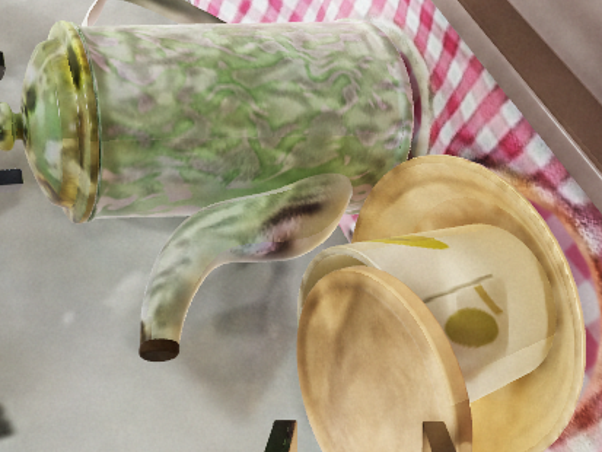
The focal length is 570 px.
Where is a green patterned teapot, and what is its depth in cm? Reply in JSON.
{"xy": [207, 120], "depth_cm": 26.5}
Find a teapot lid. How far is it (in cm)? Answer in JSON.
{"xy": [57, 131], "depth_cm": 24.1}
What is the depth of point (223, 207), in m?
0.28
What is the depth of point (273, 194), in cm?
29.2
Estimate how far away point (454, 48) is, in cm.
30.9
